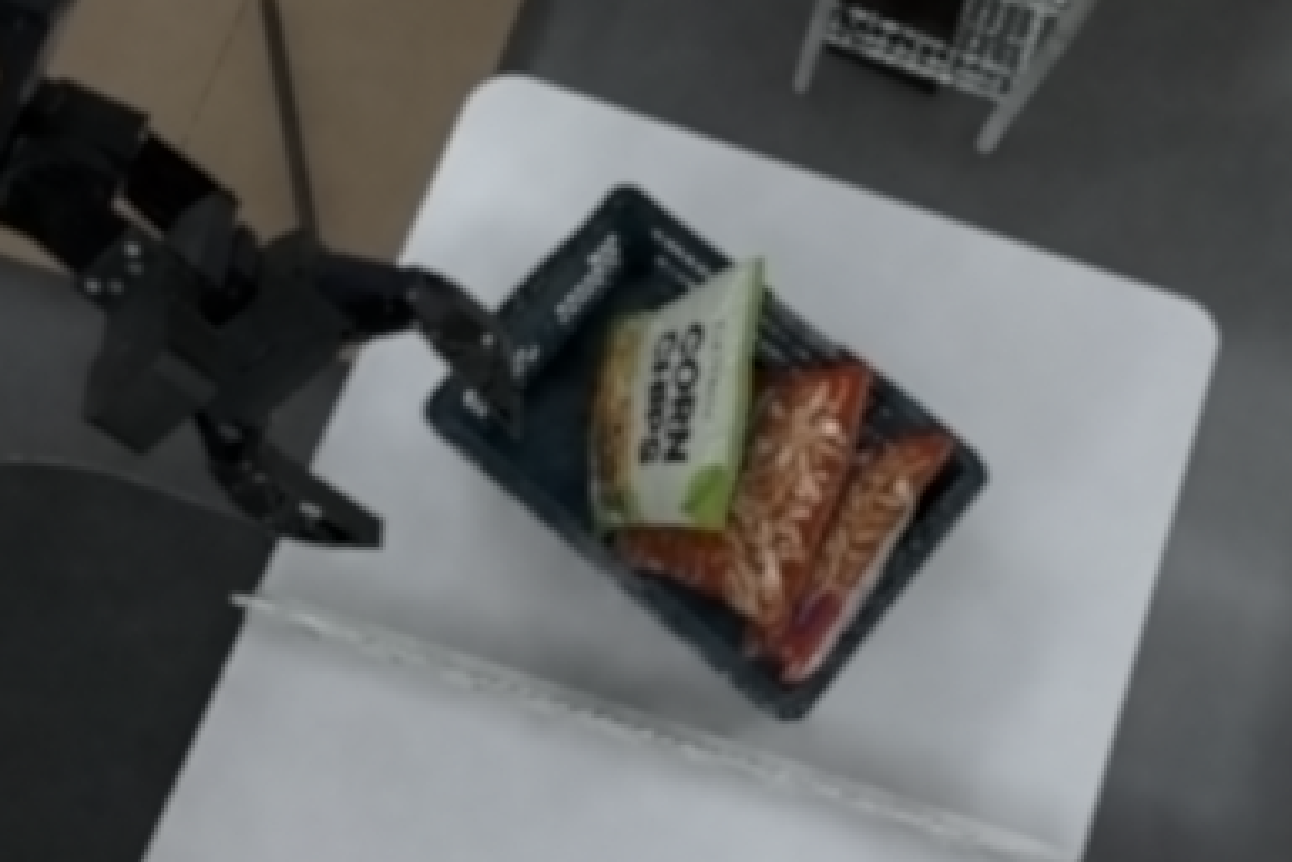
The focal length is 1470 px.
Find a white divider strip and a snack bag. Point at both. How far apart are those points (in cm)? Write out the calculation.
White divider strip: pixel (739, 759), depth ≈ 98.4 cm
Snack bag: pixel (837, 568), depth ≈ 86.4 cm
Offset across the image ≈ 16.0 cm
Depth offset = 98.4 − 86.4 = 12.0 cm
Straight-line distance = √(offset across the image² + depth offset²) = √(16.0² + 12.0²) = 20.0 cm
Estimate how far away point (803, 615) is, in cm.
86.9
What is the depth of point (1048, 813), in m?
1.02
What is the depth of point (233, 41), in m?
1.85
